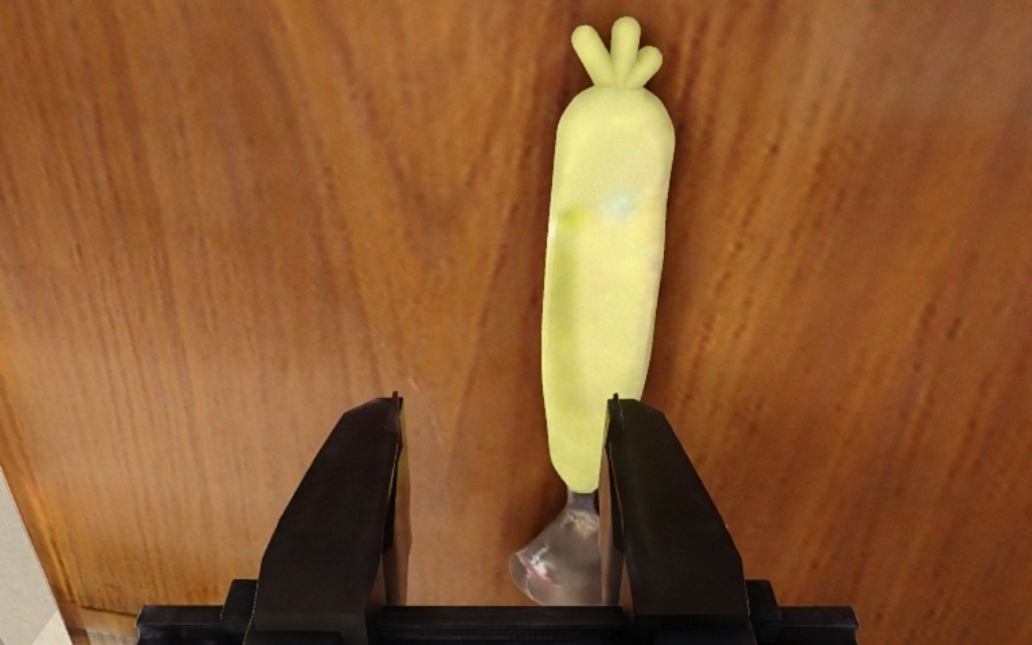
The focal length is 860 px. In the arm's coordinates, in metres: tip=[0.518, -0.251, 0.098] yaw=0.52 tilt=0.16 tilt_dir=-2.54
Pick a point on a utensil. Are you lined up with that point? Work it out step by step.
Utensil: at (621, 241)
Going straight down, the gripper lands at: (531, 341)
Gap right in the image: about 0.018 m
Gap up in the image: about 0.033 m
Image right, in the arm's axes = (cos(yaw), sin(yaw)) = (cos(0.52), sin(0.52)) = (0.868, 0.497)
Image up, in the arm's axes = (-sin(yaw), cos(yaw)) = (-0.497, 0.868)
Move = gap right * image right + gap up * image up = 0.018 * (0.868, 0.497) + 0.033 * (-0.497, 0.868) = (-0.001, 0.038) m
Target = tip + move = (0.518, -0.251) + (-0.001, 0.038) = (0.517, -0.213) m
Length of the move = sqrt((-0.001)^2 + 0.038^2) = 0.038 m
Lined up (within 0.02 m)? 0.038 >= 0.02, so no
